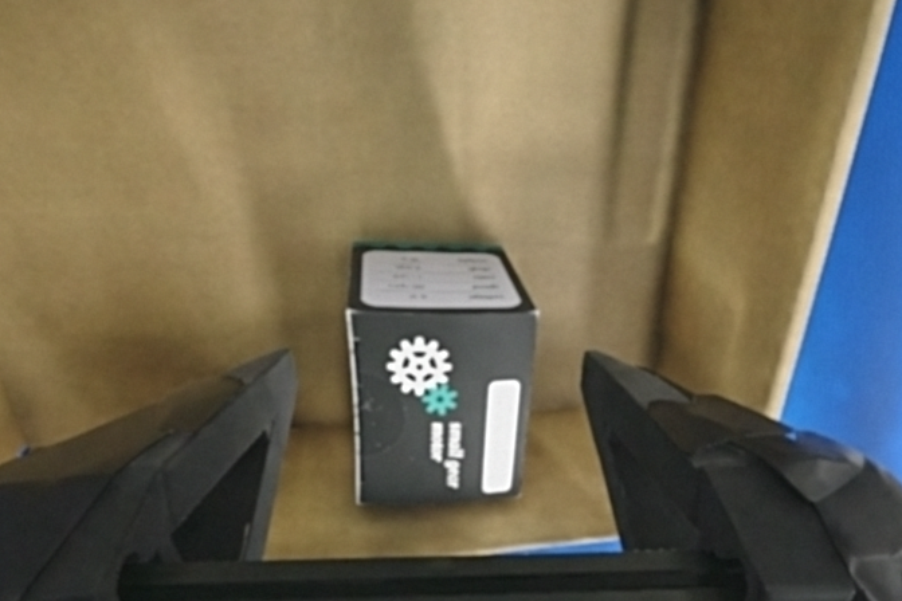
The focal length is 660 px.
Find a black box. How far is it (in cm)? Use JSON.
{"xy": [411, 301], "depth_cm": 16.2}
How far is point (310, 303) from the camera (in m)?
0.208
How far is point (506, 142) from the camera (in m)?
0.195
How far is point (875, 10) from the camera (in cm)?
12.8
